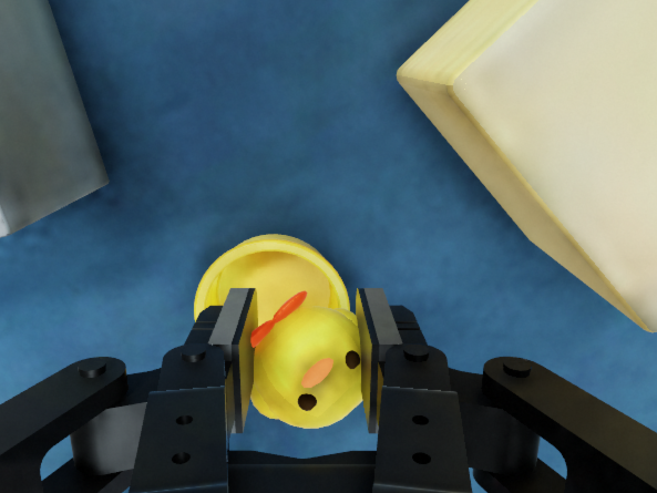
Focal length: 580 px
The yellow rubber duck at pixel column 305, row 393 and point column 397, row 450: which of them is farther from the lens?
The yellow rubber duck at pixel column 305, row 393.
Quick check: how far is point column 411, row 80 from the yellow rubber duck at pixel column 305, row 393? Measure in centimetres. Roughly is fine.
8 cm.
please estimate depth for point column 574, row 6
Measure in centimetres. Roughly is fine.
11 cm.
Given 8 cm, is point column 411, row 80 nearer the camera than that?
No.
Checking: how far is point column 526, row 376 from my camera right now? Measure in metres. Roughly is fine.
0.11 m.
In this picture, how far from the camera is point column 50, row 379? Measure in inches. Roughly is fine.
4 in.
